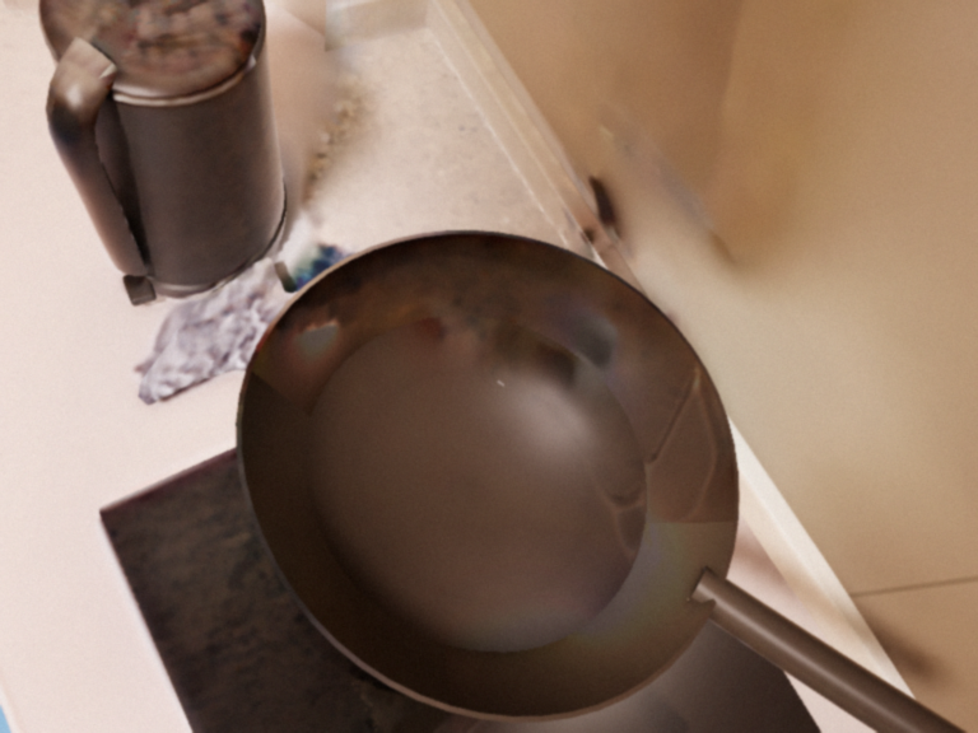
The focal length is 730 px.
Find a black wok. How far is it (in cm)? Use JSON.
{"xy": [389, 387], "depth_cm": 53.5}
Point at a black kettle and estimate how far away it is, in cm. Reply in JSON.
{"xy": [139, 94], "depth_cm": 41.6}
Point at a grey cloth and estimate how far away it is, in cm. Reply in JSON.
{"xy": [233, 309], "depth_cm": 59.5}
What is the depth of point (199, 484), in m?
0.554
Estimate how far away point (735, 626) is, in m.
0.437
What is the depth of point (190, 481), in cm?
55.3
